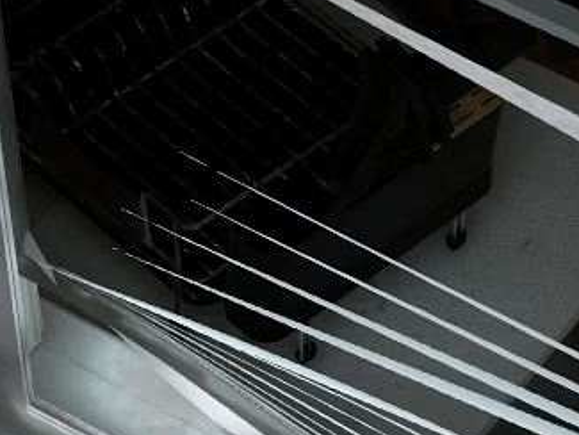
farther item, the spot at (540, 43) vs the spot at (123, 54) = the spot at (540, 43)
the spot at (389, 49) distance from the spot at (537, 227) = 0.3 m
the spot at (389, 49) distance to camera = 3.5 m
